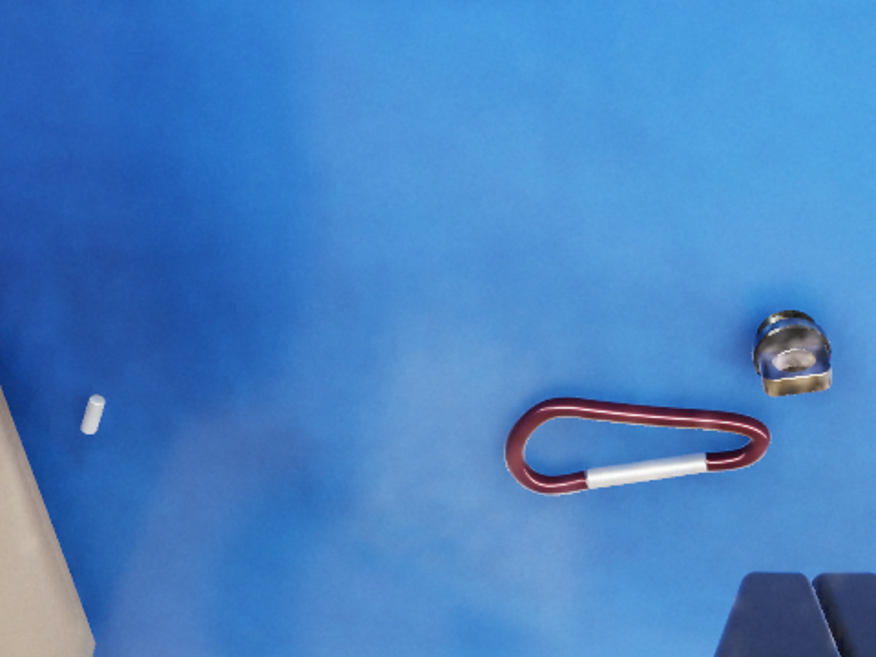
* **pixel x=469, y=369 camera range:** 23.2cm
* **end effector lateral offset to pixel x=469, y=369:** left: 3.1cm
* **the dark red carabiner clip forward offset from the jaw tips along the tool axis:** 12.2cm
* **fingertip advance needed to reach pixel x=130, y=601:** 12.6cm
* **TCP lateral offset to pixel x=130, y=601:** left: 9.8cm
